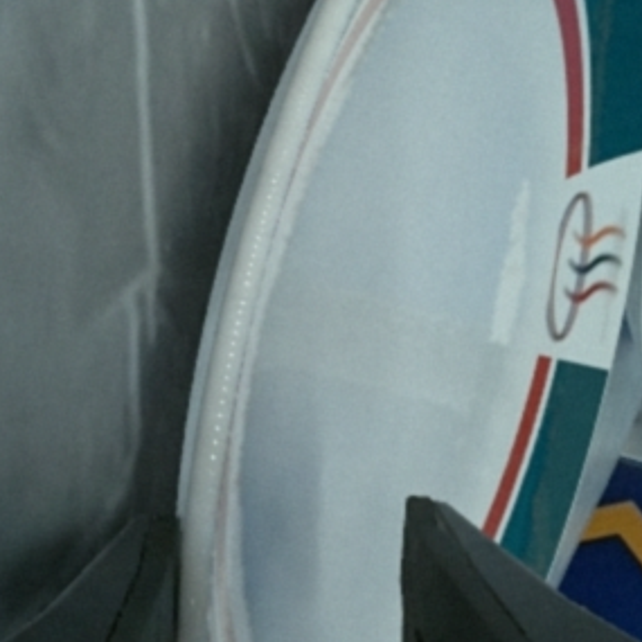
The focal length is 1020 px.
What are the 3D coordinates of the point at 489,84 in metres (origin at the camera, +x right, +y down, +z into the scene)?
(0.029, -0.041, 0.179)

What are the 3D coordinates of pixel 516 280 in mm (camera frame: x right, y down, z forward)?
(41, -9, 221)

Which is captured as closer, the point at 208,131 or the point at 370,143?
the point at 208,131

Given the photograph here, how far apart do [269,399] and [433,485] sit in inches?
3.12

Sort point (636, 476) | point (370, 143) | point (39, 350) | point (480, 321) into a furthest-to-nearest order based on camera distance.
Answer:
1. point (636, 476)
2. point (480, 321)
3. point (370, 143)
4. point (39, 350)

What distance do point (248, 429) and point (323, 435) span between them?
25 mm

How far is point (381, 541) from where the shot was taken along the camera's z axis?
184 millimetres

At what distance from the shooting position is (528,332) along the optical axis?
0.234 meters

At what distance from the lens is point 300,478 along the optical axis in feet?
0.482

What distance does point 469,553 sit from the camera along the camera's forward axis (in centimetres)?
9.6

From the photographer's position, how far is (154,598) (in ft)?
0.269

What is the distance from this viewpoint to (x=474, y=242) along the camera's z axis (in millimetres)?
191

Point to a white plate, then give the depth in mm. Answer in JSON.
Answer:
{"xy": [453, 125], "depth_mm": 168}

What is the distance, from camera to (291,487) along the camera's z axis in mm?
145

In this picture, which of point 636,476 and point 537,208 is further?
point 636,476

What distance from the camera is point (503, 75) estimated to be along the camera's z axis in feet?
0.604

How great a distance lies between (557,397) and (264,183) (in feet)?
0.553

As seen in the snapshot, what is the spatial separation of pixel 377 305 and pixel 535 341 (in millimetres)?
89
